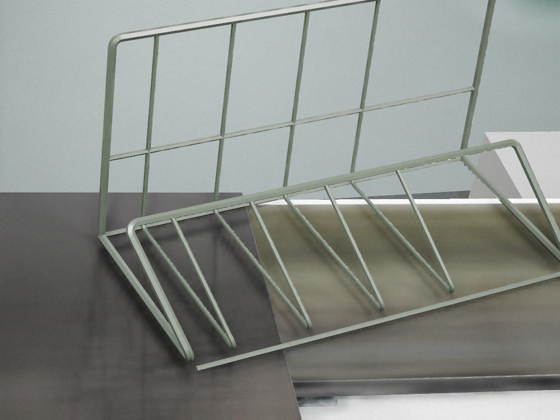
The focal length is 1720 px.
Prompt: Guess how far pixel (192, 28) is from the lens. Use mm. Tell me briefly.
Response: Close to 755 mm.

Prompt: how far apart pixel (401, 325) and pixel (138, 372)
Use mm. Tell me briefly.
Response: About 126 mm, straight-line.

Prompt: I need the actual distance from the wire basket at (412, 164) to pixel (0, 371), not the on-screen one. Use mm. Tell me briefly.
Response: I'd say 209 mm.

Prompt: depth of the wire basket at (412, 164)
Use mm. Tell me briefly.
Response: 787 mm from the camera.

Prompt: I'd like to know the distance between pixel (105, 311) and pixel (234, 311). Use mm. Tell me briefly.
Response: Somewhere around 58 mm.

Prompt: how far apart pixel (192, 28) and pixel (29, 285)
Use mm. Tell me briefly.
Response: About 135 mm, straight-line.

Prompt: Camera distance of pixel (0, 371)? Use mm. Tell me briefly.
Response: 722 mm.

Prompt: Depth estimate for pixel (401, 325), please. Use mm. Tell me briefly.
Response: 781 mm from the camera.

